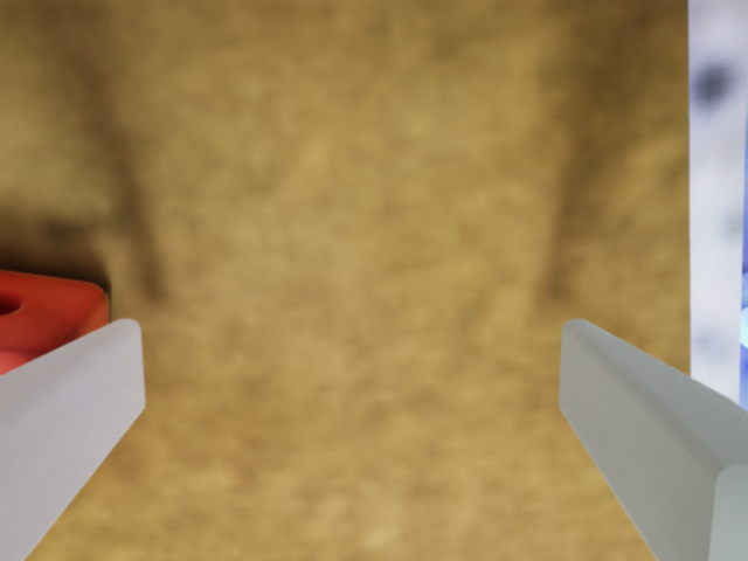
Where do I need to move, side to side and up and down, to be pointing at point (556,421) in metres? right by 0.047; down by 0.022
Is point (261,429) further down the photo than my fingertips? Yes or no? Yes.
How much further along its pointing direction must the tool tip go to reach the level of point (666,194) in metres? 0.014
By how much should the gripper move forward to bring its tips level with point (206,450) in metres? 0.027
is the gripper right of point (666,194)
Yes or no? No.
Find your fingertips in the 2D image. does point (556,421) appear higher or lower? Lower.
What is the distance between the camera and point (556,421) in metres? 0.174
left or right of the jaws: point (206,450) left
